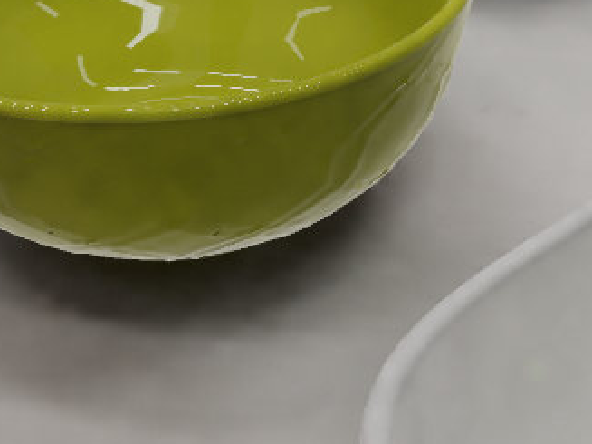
closer one? the point at (x=453, y=310) / the green bowl at pixel (x=254, y=55)
A. the green bowl at pixel (x=254, y=55)
B. the point at (x=453, y=310)
B

What's the z-distance of the point at (x=520, y=211) from the camera?
A. 13.6 cm
B. 8.2 cm
C. 22.5 cm
D. 37.2 cm
C

Tell me the distance from the camera to the point at (x=328, y=89).
A. 9.2 cm
B. 16.5 cm
B

Work out how far the green bowl at pixel (x=254, y=55) is from the point at (x=453, y=310).
A. 24.8 cm
B. 13.3 cm
B

Need depth of the point at (x=362, y=270) from the camera.
A. 10.5 cm
B. 30.1 cm
C. 21.2 cm
D. 14.9 cm
C

